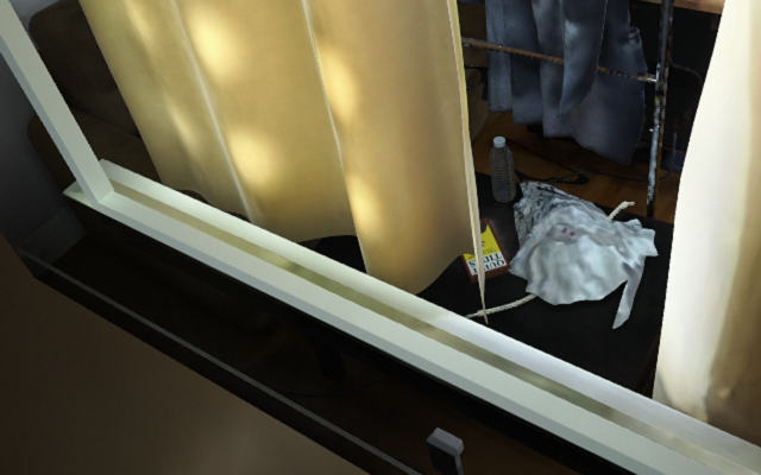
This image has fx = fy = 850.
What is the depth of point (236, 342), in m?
2.701
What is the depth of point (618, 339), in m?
1.914
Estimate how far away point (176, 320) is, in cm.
281.3
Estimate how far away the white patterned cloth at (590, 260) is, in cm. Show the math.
True span: about 33.5 cm
Endpoints: (517, 231), (640, 280)
Span in pixels = sqrt((640 - 517)^2 + (280 - 231)^2) = 132 px
Distance = focal length * true span / span in pixels = 850 * 33.5 / 132 = 215.7 cm
